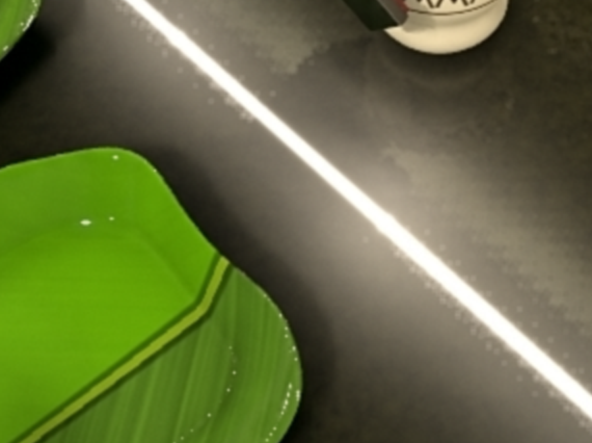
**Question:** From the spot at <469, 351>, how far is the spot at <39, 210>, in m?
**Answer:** 0.158

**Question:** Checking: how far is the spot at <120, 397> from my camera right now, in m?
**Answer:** 0.352

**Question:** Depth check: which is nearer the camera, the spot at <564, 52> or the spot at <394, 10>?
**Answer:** spot at <394, 10>

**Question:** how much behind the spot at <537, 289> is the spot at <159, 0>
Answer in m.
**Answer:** 0.078

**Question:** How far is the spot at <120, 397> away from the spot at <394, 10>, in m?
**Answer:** 0.155

